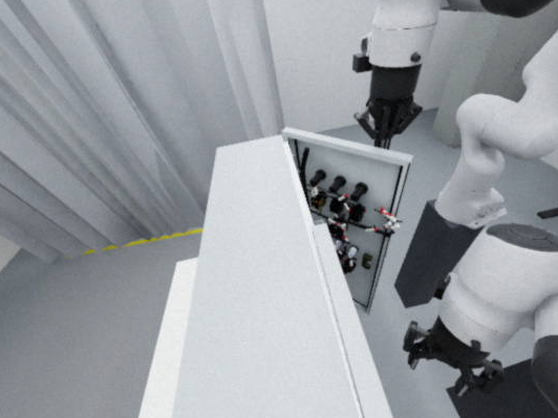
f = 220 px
distance from camera to the surface at (381, 180): 47cm
nearer the camera, the surface at (382, 255) or the surface at (259, 1): the surface at (382, 255)
the surface at (544, 291) distance from lens: 23cm
closest to lens, the surface at (201, 59) or the surface at (316, 339): the surface at (316, 339)
the surface at (544, 291) distance from the surface at (382, 255): 38cm
lens-to-surface at (256, 19) distance: 135cm
estimated 3D distance, the surface at (381, 180) to the surface at (201, 59): 160cm
